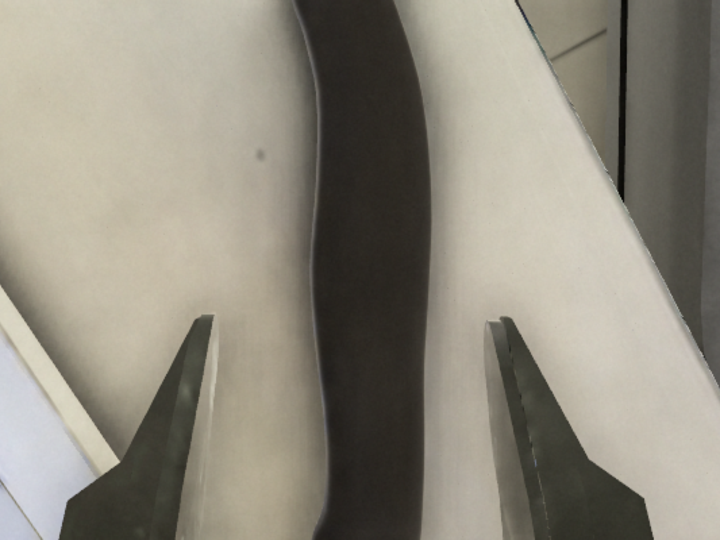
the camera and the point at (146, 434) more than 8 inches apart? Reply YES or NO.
NO
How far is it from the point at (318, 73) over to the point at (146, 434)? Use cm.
About 5.6 centimetres
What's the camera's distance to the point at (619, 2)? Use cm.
About 76.8 centimetres
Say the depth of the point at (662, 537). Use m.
About 0.167 metres
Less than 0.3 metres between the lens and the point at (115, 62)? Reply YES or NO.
YES
